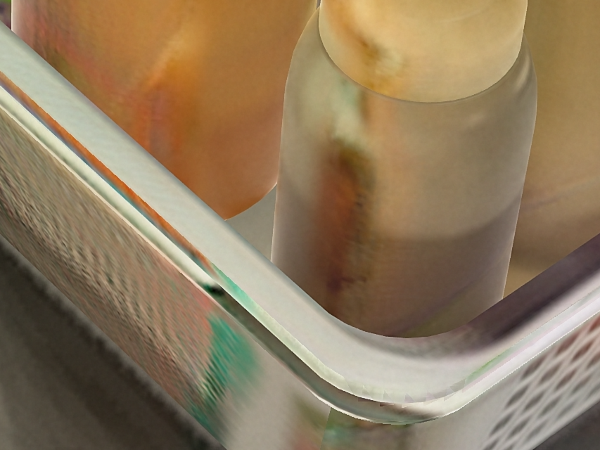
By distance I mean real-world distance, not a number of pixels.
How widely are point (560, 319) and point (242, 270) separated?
6.6 cm

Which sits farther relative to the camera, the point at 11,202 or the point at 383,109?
the point at 11,202

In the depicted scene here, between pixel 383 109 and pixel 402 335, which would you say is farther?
pixel 402 335

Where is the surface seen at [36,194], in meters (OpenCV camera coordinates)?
(-0.061, -0.007, 0.630)

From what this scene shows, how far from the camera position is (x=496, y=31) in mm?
543

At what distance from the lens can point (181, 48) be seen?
63.0 cm

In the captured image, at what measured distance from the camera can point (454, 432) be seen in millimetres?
577

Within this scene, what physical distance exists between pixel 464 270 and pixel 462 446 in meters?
0.040

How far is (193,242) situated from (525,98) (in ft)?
0.246

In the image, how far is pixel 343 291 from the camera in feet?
1.925

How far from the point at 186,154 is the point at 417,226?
10.7cm

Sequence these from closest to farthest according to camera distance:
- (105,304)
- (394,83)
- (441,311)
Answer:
(394,83) → (441,311) → (105,304)

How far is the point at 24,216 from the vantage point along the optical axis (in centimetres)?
65.1

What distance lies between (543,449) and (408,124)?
12.9cm

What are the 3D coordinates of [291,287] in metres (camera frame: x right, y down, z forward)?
(-0.002, 0.013, 0.557)

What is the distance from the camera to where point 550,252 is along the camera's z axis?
2.098ft

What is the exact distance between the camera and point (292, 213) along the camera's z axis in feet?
1.921

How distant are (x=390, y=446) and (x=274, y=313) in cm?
4.3

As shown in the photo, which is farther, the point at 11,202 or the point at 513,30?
the point at 11,202

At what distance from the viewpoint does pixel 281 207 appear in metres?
0.592

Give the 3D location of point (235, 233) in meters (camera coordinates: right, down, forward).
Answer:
(-0.013, 0.002, 0.566)

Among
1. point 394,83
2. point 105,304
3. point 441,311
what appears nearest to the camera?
point 394,83

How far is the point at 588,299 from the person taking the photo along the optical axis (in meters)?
0.560
